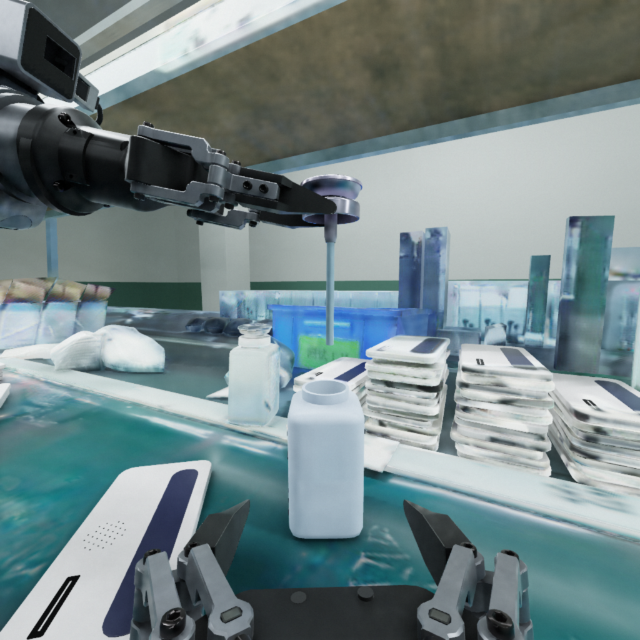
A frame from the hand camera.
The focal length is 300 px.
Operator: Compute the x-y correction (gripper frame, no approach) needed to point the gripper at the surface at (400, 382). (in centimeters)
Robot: The alignment correction needed for the surface at (400, 382) in the gripper frame is 8.6 centimeters to the right and 6.1 centimeters up.
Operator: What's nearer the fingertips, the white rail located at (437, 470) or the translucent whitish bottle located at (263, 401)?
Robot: Closest is the white rail.
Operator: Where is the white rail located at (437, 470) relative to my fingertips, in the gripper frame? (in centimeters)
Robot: You'd move 10.4 centimeters to the right, 1.5 centimeters down and 9.7 centimeters forward.
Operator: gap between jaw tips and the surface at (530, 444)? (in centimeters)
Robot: Roughly 21.5 centimeters.
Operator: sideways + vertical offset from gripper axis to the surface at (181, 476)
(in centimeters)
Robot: To center the surface at (181, 476) on the tool axis, the gripper moves 12.6 centimeters to the left and 1.8 centimeters down.
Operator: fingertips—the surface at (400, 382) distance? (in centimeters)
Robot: 18.1 centimeters from the fingertips.
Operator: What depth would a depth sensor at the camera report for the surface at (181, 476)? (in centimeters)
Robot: It's roughly 26.8 centimeters from the lens.
